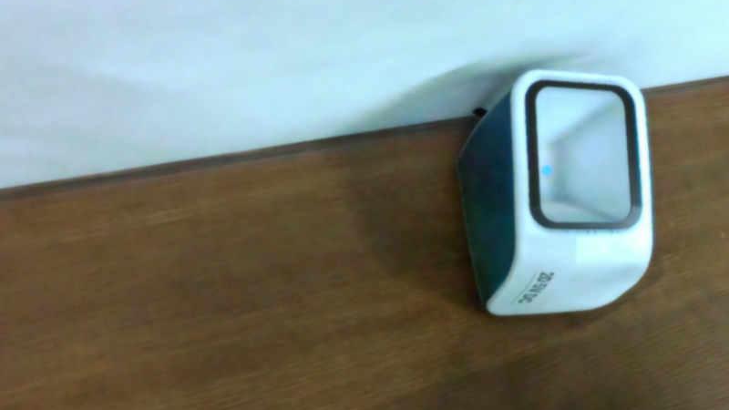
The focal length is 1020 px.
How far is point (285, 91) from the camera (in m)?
0.503
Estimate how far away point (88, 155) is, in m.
0.484
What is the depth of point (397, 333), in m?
0.537
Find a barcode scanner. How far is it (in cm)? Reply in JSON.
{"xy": [552, 246], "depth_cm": 53.5}
